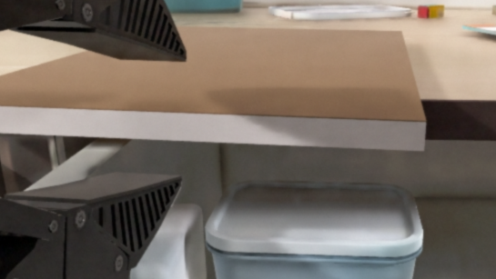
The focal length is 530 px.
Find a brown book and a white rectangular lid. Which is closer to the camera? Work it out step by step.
Brown book: at (332, 108), depth: about 20.4 cm
White rectangular lid: at (371, 13), depth: about 67.1 cm
Compare the depths: 20.4 < 67.1
Answer: brown book
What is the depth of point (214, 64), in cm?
28.9
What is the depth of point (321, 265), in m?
0.316
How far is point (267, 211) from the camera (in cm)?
35.4
